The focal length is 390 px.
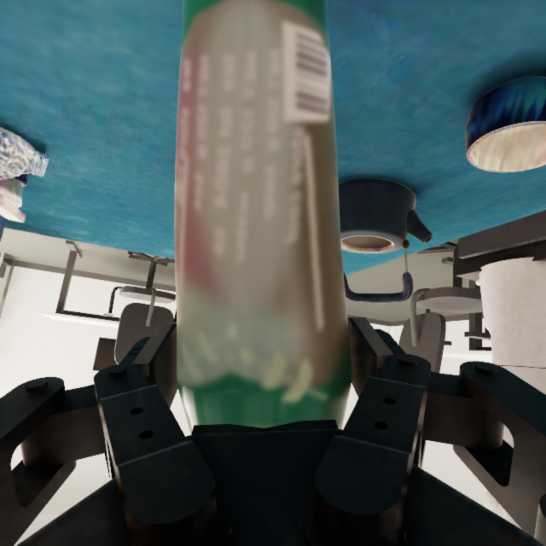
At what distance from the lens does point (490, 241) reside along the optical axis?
564mm

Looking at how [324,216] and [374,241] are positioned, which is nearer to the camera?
[324,216]

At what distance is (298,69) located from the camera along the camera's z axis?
0.133 m

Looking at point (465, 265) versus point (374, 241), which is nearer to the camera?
point (374, 241)

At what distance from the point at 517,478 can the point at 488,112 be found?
0.760 ft

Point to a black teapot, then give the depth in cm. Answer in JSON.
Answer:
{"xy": [382, 227], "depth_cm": 38.3}

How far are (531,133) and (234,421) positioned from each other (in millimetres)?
289

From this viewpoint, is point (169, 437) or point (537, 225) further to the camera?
point (537, 225)

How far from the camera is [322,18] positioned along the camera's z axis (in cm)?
14.8

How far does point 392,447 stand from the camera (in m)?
0.067

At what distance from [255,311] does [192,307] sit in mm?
22

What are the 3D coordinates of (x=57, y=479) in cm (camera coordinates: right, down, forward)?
(-5.3, 5.1, 9.8)

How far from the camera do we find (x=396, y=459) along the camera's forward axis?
0.060 meters

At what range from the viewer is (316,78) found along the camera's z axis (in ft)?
0.452

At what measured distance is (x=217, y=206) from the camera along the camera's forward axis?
124mm

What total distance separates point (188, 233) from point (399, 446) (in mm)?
91

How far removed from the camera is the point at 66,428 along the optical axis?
0.324 ft

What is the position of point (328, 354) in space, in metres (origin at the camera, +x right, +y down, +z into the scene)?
(0.017, 0.025, 0.123)
